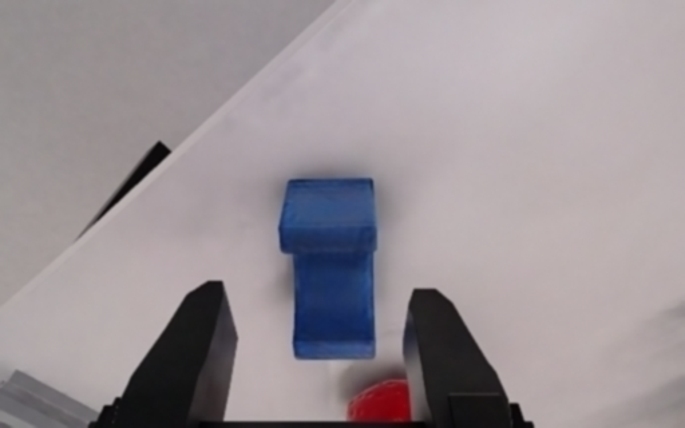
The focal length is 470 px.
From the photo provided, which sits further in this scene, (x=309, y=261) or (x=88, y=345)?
(x=88, y=345)

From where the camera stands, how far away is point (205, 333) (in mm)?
117

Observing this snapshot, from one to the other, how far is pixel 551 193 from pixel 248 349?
143mm

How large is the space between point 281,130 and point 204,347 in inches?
2.88

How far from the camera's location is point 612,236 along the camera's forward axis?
0.578ft

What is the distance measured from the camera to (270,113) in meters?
0.150

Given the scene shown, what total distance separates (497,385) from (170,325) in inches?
3.15

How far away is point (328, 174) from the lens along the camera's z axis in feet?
0.533

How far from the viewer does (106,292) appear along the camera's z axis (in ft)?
0.635

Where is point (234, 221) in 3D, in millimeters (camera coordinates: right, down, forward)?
(-40, 3, 174)

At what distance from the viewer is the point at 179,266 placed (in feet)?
0.610

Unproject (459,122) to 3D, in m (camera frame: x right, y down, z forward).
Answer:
(0.038, -0.030, 0.152)

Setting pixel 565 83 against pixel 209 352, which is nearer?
pixel 209 352

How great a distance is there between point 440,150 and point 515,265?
6.1 cm

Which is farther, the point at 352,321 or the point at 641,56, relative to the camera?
the point at 352,321

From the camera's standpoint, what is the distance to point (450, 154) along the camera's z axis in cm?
15.8

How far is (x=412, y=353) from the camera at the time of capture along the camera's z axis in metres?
0.127
